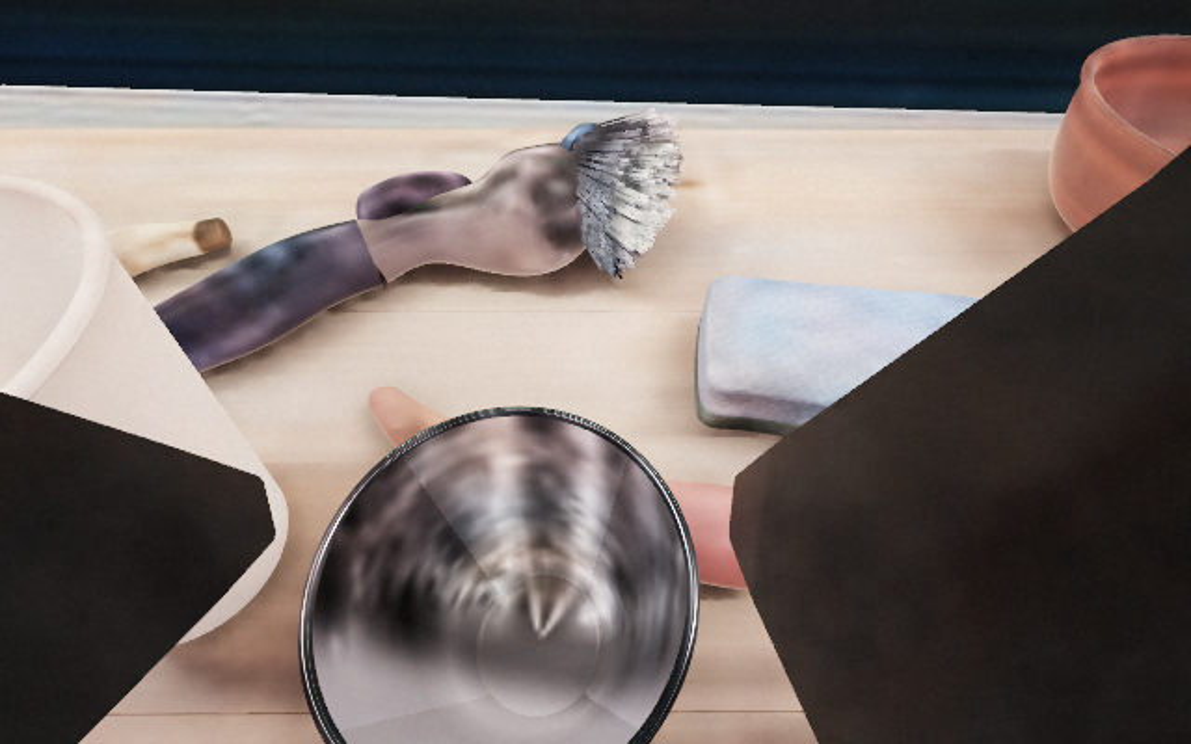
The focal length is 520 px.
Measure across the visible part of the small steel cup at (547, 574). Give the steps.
Real size ≈ 6.9 cm
Edges: (307, 574), (699, 574)
Size in pixels = 699 − 307 = 392 px
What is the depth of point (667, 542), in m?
0.103
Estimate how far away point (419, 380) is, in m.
0.212
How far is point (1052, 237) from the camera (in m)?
0.262
